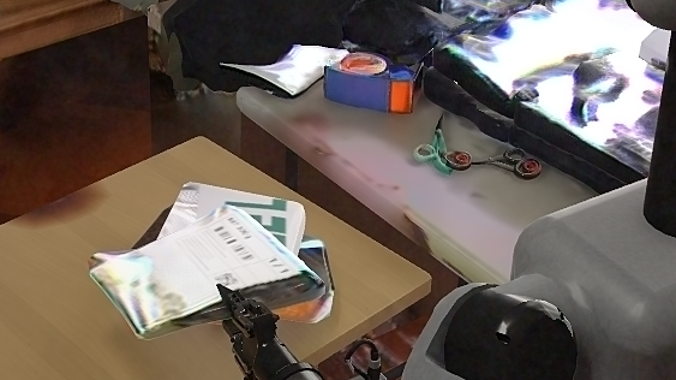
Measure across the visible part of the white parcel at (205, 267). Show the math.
True size ≈ 23.3 cm
Opposite edges: (104, 292), (286, 248)
Size in the image = sqrt((286 - 104)^2 + (292 - 248)^2) = 187 px
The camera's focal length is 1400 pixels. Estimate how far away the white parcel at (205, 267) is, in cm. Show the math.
Distance from the camera = focal length * true size / size in the image = 1400 * 23.3 / 187 = 174.4 cm
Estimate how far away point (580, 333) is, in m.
1.214
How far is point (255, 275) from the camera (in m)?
1.716
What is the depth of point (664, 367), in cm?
119.1
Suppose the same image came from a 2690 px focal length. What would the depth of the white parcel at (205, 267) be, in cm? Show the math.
Distance from the camera = focal length * true size / size in the image = 2690 * 23.3 / 187 = 335.2 cm
